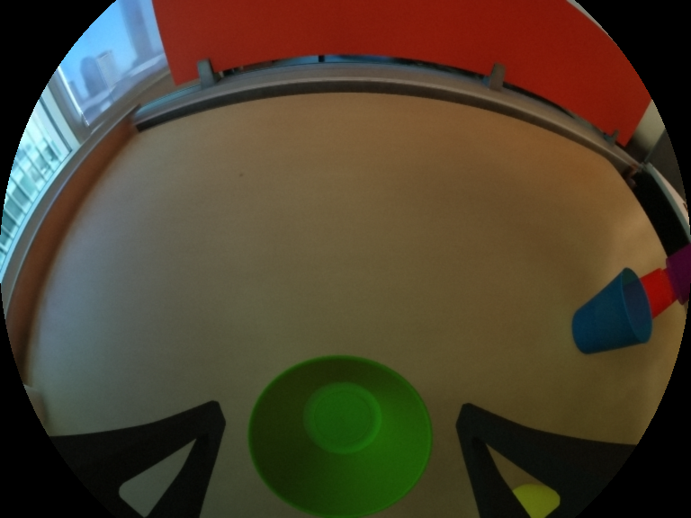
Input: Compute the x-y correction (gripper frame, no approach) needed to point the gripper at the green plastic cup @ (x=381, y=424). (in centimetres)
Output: 3 cm right, 6 cm down
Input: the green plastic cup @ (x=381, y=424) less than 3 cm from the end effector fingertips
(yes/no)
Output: no
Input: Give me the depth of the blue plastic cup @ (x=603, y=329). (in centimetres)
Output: approx. 12 cm
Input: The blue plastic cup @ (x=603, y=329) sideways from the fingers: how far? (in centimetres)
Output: 24 cm right
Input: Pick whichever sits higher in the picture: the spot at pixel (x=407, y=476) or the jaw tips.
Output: the jaw tips
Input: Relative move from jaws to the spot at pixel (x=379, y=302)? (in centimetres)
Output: 3 cm right, 1 cm up, 12 cm forward
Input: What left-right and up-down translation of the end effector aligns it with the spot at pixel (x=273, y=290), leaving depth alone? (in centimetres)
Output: 6 cm left, 2 cm up
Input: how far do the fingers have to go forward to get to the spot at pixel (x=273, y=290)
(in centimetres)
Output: approx. 12 cm
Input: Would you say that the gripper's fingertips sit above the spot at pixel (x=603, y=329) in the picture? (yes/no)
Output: no
